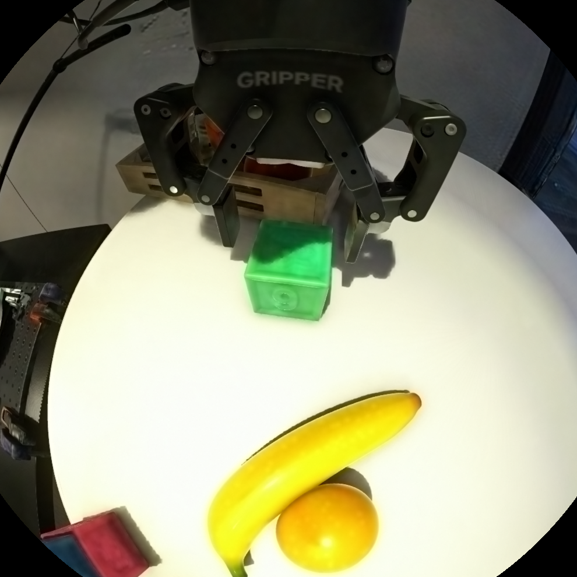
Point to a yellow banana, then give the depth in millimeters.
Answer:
(366, 428), 121 millimeters

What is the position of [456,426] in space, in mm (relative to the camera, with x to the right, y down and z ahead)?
(137, 112, 143)

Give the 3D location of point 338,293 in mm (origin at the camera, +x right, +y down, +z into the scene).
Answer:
(44, 4, 208)

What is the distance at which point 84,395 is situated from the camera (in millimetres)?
152

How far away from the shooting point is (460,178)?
33.1 cm

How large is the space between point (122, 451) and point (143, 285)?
156 millimetres

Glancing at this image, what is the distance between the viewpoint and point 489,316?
7.63 inches

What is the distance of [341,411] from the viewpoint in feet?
0.45

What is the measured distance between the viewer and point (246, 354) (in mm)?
180

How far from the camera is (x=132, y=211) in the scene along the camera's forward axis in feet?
0.90

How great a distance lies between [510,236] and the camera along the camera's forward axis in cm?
26.1

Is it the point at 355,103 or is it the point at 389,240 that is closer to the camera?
the point at 355,103

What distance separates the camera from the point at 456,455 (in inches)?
5.13

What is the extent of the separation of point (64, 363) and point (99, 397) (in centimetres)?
6.4

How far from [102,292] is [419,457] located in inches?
12.97

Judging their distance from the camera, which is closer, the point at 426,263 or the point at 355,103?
the point at 355,103

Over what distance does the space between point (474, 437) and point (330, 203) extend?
0.26 meters

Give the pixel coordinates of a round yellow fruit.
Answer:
(311,522)

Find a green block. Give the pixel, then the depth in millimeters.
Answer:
(280, 266), 157 millimeters
